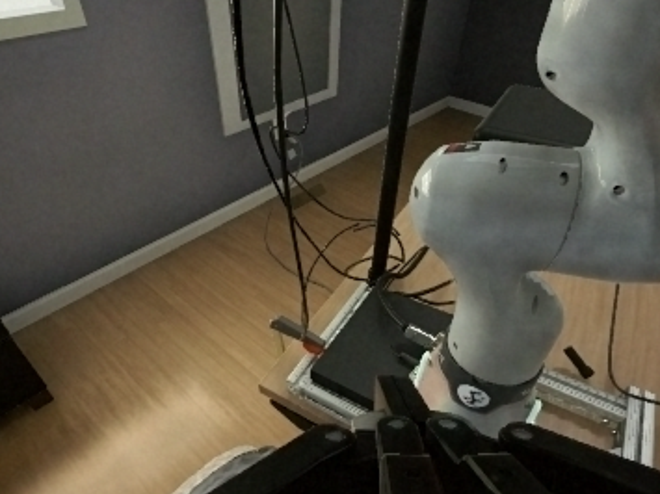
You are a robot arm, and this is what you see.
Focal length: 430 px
Looking down the gripper's axis, how far ahead of the tips is pixel (653, 45)?
A: 4.8 inches
B: 10.5 inches
A
How far in front of the end effector tip, along its axis, is pixel (612, 97)?
A: 3.8 inches
B: 5.5 inches
B
I need to line up with pixel (612, 97). How far sideways?
A: left by 6.5 inches
B: right by 6.5 inches
B
how far should the hand go to the side and up or down to be in front of pixel (448, 199)
A: right by 3.4 inches and down by 3.3 inches
B: right by 3.4 inches and up by 3.3 inches
C: left by 3.4 inches and up by 3.3 inches
D: left by 3.4 inches and down by 3.3 inches
B
Alignment to pixel (653, 45), two components please: lateral and vertical.
A: left by 6.9 inches and down by 6.7 inches
B: right by 6.9 inches and down by 6.7 inches
C: left by 6.9 inches and up by 6.7 inches
D: right by 6.9 inches and up by 6.7 inches
D
